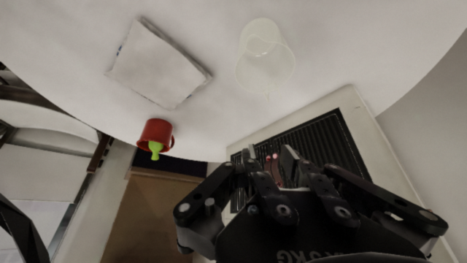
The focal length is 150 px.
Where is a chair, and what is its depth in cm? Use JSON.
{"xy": [39, 183], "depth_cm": 91.7}
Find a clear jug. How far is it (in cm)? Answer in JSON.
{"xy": [263, 65], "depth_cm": 26.4}
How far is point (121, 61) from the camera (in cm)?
26.8
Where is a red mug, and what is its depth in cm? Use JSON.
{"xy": [163, 131], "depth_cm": 43.2}
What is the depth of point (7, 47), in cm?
26.3
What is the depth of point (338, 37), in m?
0.25
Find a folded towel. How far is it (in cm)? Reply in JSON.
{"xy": [174, 66], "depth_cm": 27.4}
